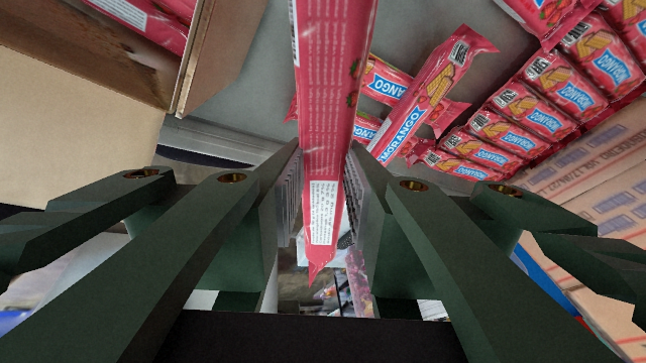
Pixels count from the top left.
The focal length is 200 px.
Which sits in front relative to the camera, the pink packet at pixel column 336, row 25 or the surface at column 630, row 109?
The pink packet at pixel column 336, row 25.
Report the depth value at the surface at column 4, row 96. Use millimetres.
120 mm.
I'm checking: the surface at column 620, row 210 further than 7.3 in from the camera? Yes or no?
Yes.
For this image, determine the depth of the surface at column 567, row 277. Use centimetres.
34.7 cm.
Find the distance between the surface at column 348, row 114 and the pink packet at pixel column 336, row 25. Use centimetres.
2.9 cm.
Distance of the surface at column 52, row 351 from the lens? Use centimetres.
1.4 cm.
